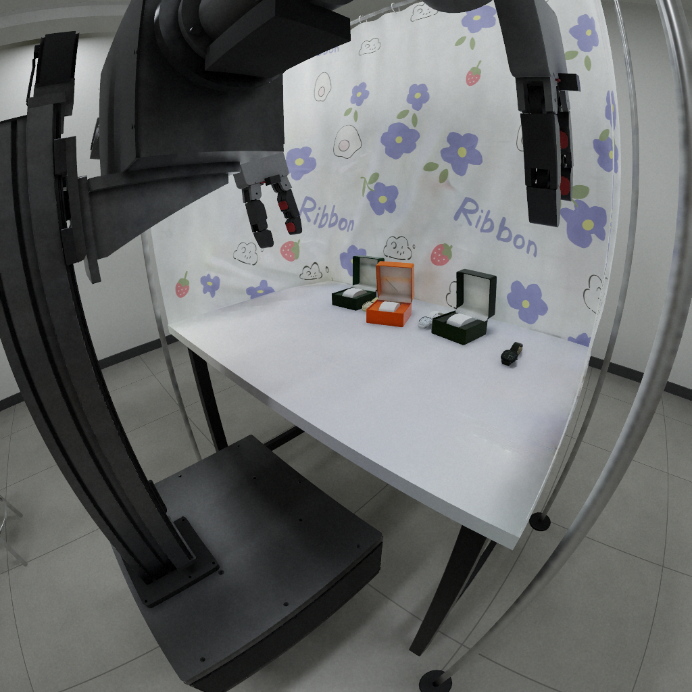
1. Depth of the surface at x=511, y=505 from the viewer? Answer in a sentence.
The surface at x=511, y=505 lies at roughly 337 mm from the camera.
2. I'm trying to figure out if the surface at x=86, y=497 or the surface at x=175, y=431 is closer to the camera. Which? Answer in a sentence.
Measured from the camera, the closer of the surface at x=86, y=497 and the surface at x=175, y=431 is the surface at x=86, y=497.
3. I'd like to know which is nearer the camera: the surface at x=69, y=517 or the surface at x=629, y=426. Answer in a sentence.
Of the surface at x=69, y=517 and the surface at x=629, y=426, the shallower in depth is the surface at x=629, y=426.
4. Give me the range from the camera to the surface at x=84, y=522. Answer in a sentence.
The z-distance from the camera to the surface at x=84, y=522 is 994 mm.
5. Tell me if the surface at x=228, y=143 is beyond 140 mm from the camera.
Yep
